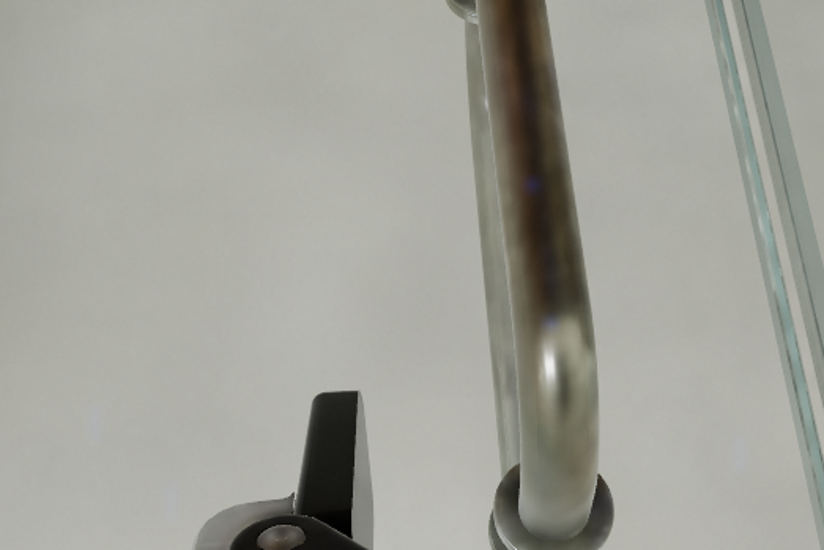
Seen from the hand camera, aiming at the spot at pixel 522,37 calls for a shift up.
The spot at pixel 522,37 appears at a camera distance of 27.8 cm.
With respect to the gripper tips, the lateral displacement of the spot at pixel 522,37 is 0.7 cm to the left.
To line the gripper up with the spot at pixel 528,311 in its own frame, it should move 1.0 cm to the left and 1.5 cm down.
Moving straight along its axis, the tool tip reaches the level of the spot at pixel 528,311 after 7.6 cm.
